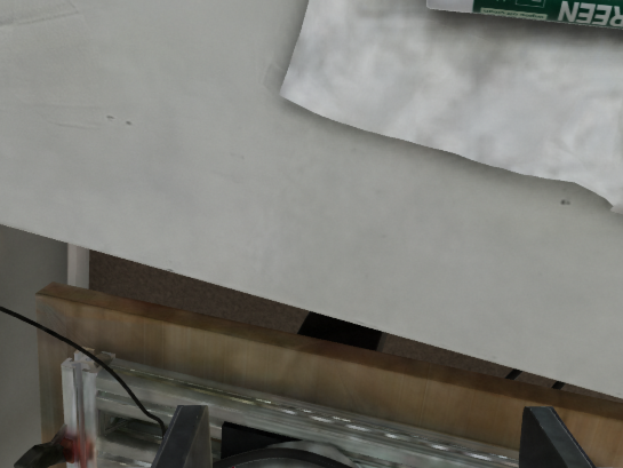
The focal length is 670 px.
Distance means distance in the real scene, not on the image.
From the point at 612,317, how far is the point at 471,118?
0.357 ft

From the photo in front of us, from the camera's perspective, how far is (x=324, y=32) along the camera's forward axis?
0.881ft

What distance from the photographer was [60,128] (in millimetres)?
326

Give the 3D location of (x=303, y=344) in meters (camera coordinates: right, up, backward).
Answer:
(-0.007, -0.103, -0.625)

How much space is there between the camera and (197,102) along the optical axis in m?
0.30

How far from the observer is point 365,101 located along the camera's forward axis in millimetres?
276

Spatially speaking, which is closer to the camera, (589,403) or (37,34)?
(37,34)

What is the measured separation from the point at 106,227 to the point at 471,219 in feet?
0.59

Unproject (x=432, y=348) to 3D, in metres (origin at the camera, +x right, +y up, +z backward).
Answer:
(0.279, -0.263, -1.542)

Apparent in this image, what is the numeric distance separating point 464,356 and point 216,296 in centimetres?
60.5

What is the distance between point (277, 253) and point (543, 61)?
0.14 m

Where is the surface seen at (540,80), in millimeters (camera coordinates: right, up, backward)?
(85, 57, -249)

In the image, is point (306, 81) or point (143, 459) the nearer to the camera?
point (306, 81)

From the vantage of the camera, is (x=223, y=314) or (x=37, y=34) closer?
(x=37, y=34)

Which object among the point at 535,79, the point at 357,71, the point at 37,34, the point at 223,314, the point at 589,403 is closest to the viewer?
the point at 535,79

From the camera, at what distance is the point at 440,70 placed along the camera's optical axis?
266 millimetres

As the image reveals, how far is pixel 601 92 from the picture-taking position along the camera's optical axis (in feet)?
0.78

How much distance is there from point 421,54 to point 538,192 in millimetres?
75

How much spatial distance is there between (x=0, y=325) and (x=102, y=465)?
87.7 centimetres

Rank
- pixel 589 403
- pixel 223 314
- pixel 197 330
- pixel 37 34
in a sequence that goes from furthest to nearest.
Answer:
pixel 223 314 → pixel 197 330 → pixel 589 403 → pixel 37 34

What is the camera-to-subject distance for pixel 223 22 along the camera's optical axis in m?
0.29

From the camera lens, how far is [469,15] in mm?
258

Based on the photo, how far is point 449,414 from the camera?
59.7 cm
